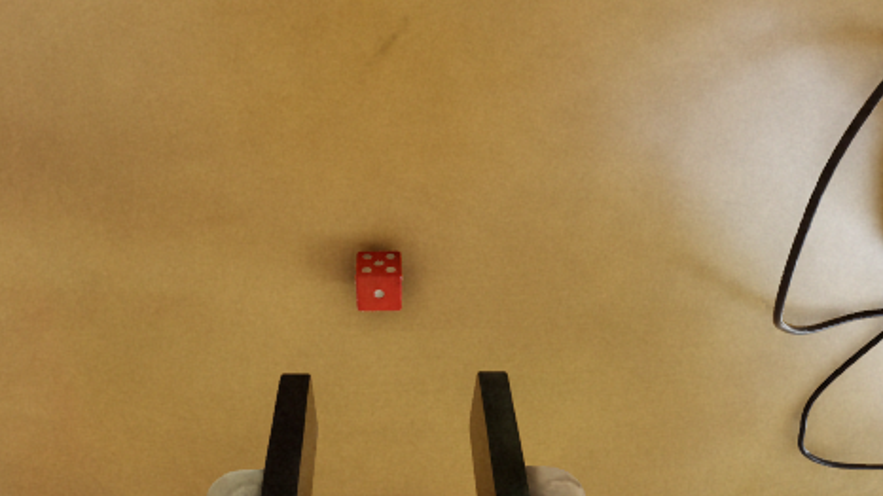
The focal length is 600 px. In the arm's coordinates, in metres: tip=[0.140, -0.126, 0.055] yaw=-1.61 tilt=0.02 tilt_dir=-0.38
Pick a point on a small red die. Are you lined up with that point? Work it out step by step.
Small red die: at (385, 296)
Where the gripper would land: (391, 280)
Gap right in the image ~ -0.002 m
Gap up in the image ~ -0.006 m
Image right, in the arm's axes = (cos(yaw), sin(yaw)) = (cos(-1.61), sin(-1.61)) = (-0.039, -0.999)
Image up, in the arm's axes = (-sin(yaw), cos(yaw)) = (0.999, -0.039)
Move = gap right * image right + gap up * image up = -0.002 * (-0.039, -0.999) + (-0.006) * (0.999, -0.039) = (-0.006, 0.002) m
New position = tip + move = (0.140, -0.126) + (-0.006, 0.002) = (0.134, -0.124) m
Length of the move = sqrt((-0.006)**2 + 0.002**2) = 0.006 m
Lined up (within 0.02 m)? 0.006 < 0.02, so yes
